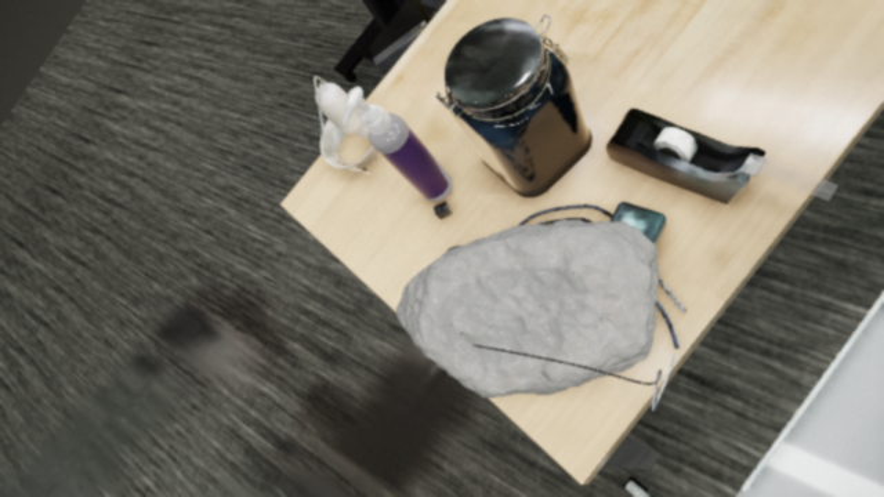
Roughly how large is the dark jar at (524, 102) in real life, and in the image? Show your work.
True span ≈ 20.2 cm
Endpoints: (473, 29), (570, 168)
Span in the image = √((570 - 473)² + (168 - 29)²) = 169 px
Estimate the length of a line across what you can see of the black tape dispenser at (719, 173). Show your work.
True span ≈ 5.8 cm
Endpoints: (711, 199), (728, 145)
Span in the image = √((728 - 711)² + (199 - 145)²) = 57 px
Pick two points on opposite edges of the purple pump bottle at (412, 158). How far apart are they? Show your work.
True span ≈ 4.5 cm
Endpoints: (397, 172), (425, 147)
Span in the image = √((425 - 397)² + (172 - 147)²) = 38 px
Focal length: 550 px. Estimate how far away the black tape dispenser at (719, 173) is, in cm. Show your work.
Distance = focal length · true span / span in the image = 550 · 5.8 / 57 = 56.0 cm
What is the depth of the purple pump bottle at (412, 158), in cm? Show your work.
Distance = focal length · true span / span in the image = 550 · 4.5 / 38 = 65.1 cm
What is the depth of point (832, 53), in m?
0.60
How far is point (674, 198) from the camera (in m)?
0.61
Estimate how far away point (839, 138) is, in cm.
56.7
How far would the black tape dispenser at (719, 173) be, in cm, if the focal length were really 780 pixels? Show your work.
Distance = focal length · true span / span in the image = 780 · 5.8 / 57 = 79.4 cm
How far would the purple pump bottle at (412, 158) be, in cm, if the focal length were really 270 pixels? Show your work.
Distance = focal length · true span / span in the image = 270 · 4.5 / 38 = 32.0 cm
